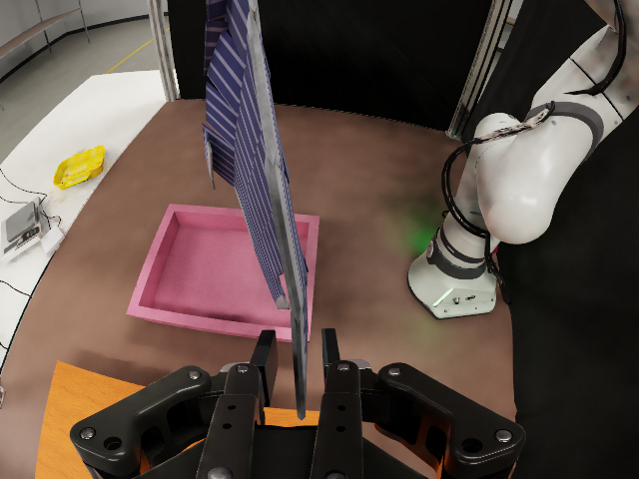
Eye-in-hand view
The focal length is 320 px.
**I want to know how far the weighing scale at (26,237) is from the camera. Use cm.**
65.0 cm.

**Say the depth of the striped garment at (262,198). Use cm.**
36.3 cm.

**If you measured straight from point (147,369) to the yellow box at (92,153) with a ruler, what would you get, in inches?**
31.3 in.

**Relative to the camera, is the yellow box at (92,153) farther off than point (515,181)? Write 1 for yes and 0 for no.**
1

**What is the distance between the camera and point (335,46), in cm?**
91.3 cm.

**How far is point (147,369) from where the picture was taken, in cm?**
53.5 cm.

